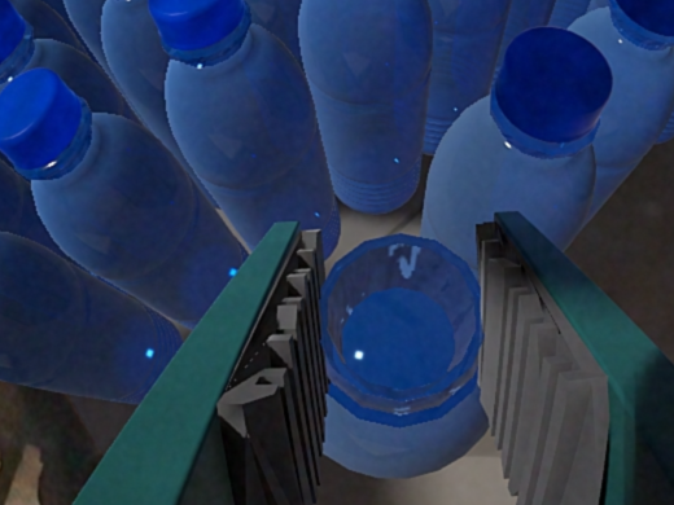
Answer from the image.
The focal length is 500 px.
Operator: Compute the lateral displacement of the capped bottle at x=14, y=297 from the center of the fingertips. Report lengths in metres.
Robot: I'd say 0.125 m left.
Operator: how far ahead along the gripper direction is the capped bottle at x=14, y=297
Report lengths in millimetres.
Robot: The capped bottle at x=14, y=297: 50 mm.
